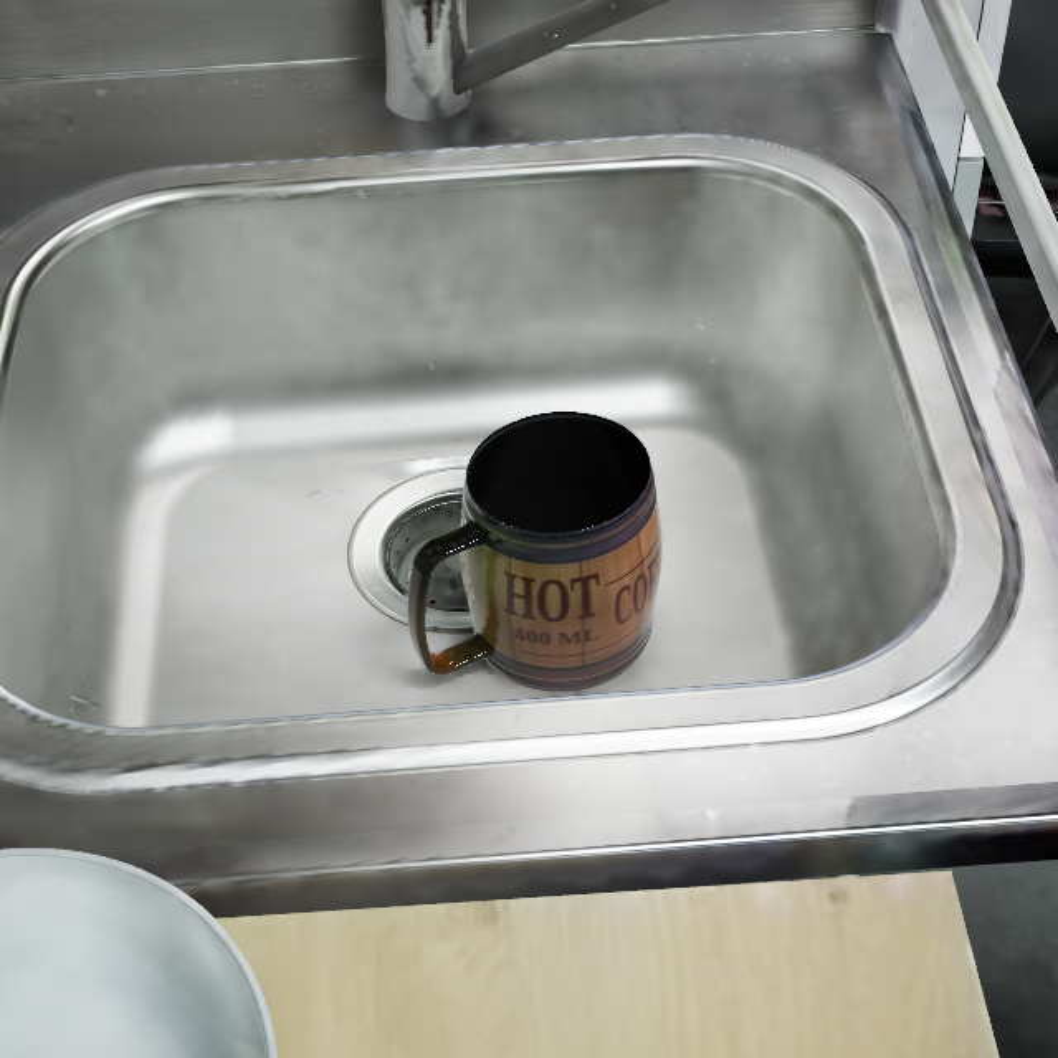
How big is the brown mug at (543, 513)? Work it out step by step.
Real size ≈ 13.2 cm
Endpoints: (518, 684), (559, 411)
Apparent size = sqrt((559 - 518)^2 + (684 - 411)^2) = 276 px
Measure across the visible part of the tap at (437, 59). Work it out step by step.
Real size ≈ 4.1 cm
Endpoints: (386, 61), (465, 58)
Apparent size = sqrt((465 - 386)^2 + (61 - 58)^2) = 79 px
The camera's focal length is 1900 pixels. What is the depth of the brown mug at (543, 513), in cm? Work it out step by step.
Depth = focal length * real size / apparent size = 1900 * 13.2 / 276 = 90.9 cm
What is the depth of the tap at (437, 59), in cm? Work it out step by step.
Depth = focal length * real size / apparent size = 1900 * 4.1 / 79 = 98.6 cm
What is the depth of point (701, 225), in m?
0.985
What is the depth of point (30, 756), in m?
0.705
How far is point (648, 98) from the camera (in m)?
1.009
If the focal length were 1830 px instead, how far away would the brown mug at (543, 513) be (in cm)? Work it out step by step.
Depth = focal length * real size / apparent size = 1830 * 13.2 / 276 = 87.5 cm
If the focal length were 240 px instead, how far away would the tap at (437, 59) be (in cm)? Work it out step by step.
Depth = focal length * real size / apparent size = 240 * 4.1 / 79 = 12.5 cm
